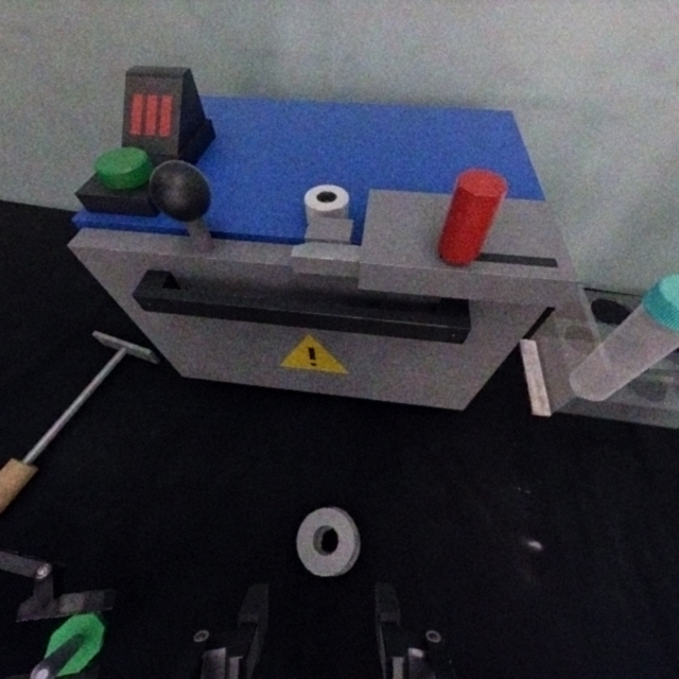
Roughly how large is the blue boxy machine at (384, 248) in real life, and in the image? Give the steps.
Physical size ≈ 21.8 cm
Opposite edges: (81, 208), (577, 274)
Apparent size = √((577 - 81)² + (274 - 208)²) = 500 px
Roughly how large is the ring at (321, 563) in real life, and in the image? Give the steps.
Physical size ≈ 3.5 cm
Opposite edges: (297, 542), (354, 542)
Apparent size = 354 - 297 = 57 px
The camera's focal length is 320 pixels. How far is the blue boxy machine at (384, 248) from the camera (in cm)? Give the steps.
Distance = focal length × physical size / apparent size = 320 × 21.8 / 500 = 14.0 cm
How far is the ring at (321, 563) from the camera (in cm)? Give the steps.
Distance = focal length × physical size / apparent size = 320 × 3.5 / 57 = 19.6 cm
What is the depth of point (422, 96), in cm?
25.6
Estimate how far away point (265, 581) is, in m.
0.210
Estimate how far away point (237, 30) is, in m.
0.247
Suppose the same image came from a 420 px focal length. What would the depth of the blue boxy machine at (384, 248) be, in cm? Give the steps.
Distance = focal length × physical size / apparent size = 420 × 21.8 / 500 = 18.3 cm
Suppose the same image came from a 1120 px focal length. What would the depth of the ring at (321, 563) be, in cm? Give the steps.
Distance = focal length × physical size / apparent size = 1120 × 3.5 / 57 = 68.8 cm
